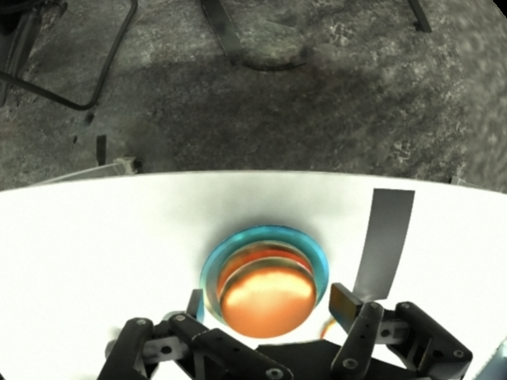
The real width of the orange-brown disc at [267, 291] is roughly 6.2 cm.
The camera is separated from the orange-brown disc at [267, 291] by 14.0 cm.
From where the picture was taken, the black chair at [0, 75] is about 31.5 cm away.
